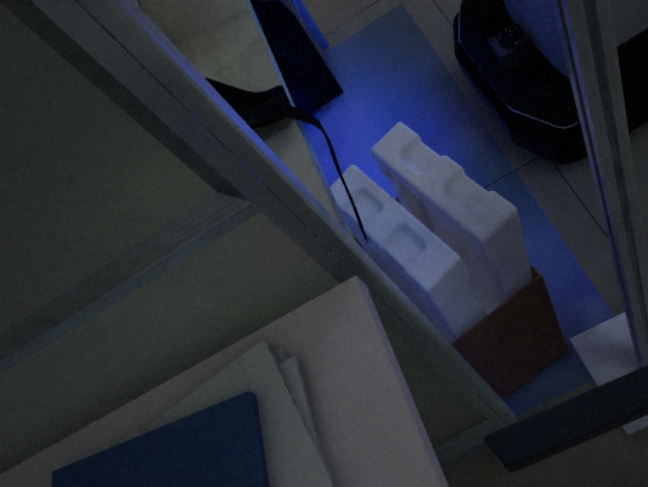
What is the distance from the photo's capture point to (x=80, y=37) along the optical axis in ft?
1.23

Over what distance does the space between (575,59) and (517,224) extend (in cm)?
39.5

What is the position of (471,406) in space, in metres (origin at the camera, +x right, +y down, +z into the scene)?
(0.244, 0.269, 1.060)

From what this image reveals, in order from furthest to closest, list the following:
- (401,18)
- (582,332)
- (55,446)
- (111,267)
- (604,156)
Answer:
(401,18) → (582,332) → (55,446) → (604,156) → (111,267)

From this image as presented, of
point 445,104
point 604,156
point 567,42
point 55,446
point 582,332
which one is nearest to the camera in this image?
point 567,42

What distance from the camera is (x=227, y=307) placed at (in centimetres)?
63.0

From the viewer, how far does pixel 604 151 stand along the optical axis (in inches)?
23.52

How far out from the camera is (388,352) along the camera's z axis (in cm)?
58.0

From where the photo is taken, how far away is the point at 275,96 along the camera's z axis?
0.76 metres

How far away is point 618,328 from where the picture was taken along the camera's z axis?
1.21 metres

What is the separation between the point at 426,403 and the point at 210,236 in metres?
0.57

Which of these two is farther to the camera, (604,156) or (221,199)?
(604,156)

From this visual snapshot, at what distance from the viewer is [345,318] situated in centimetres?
61.1

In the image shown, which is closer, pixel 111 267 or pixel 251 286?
pixel 111 267

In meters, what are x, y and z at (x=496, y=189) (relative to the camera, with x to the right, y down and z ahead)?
(0.397, -0.124, 1.470)

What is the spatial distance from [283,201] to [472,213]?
414 millimetres

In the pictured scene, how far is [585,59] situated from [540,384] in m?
0.87

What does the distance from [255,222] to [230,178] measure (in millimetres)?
60

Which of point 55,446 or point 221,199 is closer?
point 221,199

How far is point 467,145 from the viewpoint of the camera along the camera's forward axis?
61.49 inches

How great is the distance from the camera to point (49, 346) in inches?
23.12

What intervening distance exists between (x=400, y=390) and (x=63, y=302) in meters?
0.30

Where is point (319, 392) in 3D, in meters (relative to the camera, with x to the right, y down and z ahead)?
(-0.004, 0.137, 0.588)
